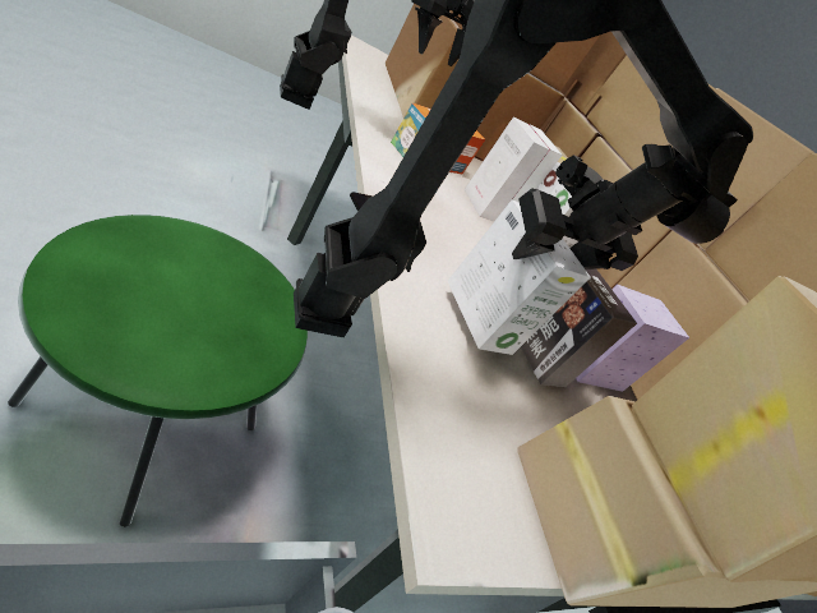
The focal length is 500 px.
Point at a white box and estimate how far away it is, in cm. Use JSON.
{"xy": [512, 289], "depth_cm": 66.8}
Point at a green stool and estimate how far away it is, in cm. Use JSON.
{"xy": [179, 356], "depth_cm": 85.4}
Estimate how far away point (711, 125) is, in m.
0.479
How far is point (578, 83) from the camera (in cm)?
127.2
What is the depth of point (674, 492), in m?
0.464
